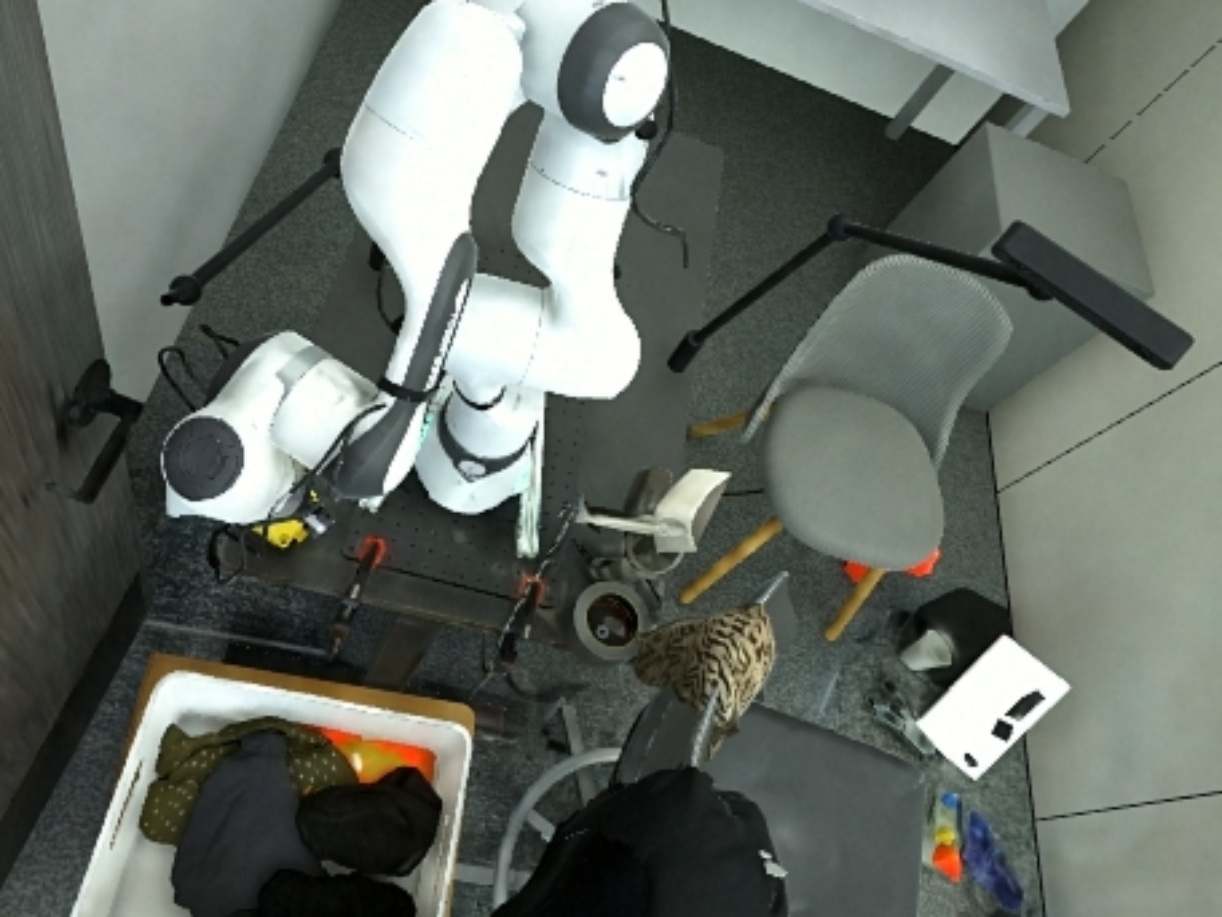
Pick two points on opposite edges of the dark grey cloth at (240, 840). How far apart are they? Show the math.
True size ~ 15.4 cm
Edge pixels: (185, 830), (310, 854)
Apparent size = sqrt((310 - 185)**2 + (854 - 830)**2) = 127 px
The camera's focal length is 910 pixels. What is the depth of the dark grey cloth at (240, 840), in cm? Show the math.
Distance = focal length * true size / apparent size = 910 * 15.4 / 127 = 110.3 cm
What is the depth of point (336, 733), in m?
1.198
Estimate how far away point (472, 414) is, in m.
1.074
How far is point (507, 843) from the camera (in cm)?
164.3
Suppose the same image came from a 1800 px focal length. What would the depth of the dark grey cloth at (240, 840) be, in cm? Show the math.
Distance = focal length * true size / apparent size = 1800 * 15.4 / 127 = 218.3 cm
